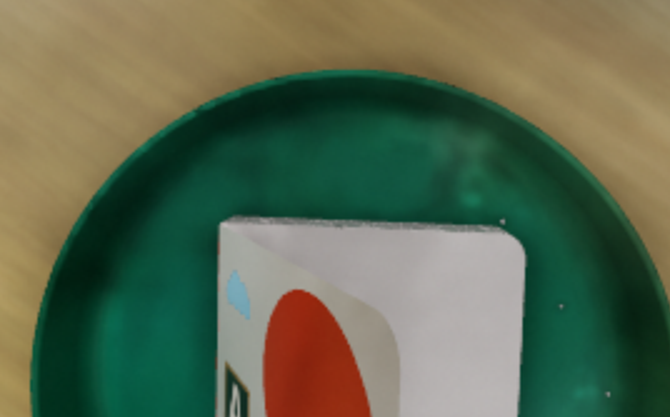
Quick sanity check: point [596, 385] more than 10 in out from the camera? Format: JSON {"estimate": false}
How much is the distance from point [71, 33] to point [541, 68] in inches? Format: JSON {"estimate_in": 6.0}
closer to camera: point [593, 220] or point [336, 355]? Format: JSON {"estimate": "point [336, 355]"}
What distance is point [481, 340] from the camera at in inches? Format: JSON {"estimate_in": 5.7}
